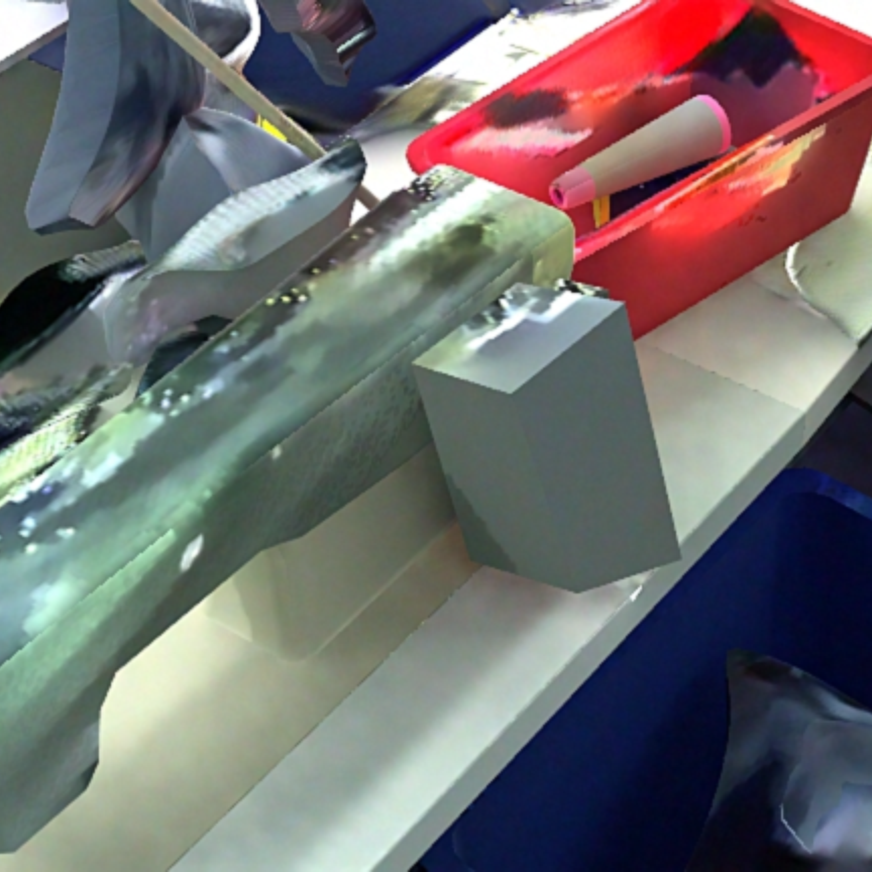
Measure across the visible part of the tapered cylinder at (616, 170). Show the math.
Real span ~ 16.8 cm
Opposite edges: (555, 201), (726, 116)
Apparent span = sqrt((726 - 555)**2 + (201 - 116)**2) = 191 px
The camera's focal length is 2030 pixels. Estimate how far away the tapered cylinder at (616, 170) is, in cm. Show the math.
Depth = focal length * real span / apparent span = 2030 * 16.8 / 191 = 178.6 cm
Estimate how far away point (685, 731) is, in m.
1.704
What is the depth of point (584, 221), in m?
1.778
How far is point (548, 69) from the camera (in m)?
1.701
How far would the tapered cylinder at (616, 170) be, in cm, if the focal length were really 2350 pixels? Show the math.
Depth = focal length * real span / apparent span = 2350 * 16.8 / 191 = 206.7 cm
